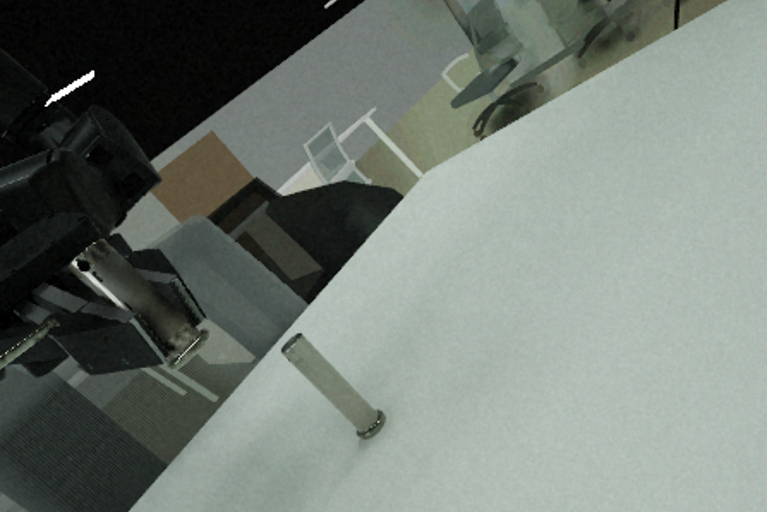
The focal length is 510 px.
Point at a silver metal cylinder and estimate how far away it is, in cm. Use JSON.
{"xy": [105, 270], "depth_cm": 22.0}
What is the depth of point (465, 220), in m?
0.420
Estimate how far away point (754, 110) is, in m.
0.247
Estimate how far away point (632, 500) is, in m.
0.139
